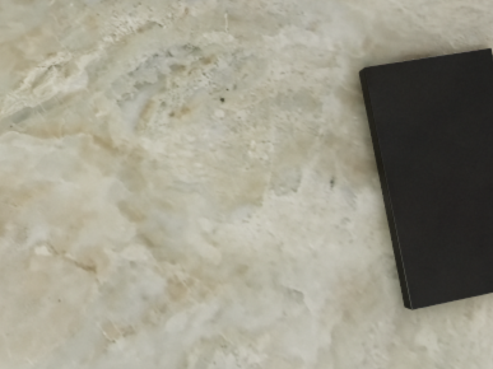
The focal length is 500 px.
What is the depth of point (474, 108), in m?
0.29
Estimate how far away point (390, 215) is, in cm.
28.4
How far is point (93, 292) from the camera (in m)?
0.27
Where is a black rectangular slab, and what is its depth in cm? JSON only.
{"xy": [418, 129], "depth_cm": 28.6}
